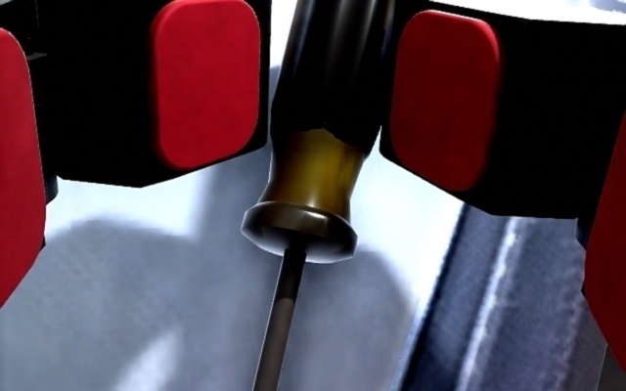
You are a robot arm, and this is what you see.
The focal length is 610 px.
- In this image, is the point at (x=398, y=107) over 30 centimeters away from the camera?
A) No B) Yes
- A
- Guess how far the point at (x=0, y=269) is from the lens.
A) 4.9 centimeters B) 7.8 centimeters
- B
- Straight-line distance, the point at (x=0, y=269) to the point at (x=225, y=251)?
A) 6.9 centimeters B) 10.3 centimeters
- B
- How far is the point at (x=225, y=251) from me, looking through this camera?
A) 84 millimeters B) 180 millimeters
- B
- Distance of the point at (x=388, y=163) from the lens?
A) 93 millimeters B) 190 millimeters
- B
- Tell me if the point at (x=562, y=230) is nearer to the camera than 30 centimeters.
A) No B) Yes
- B
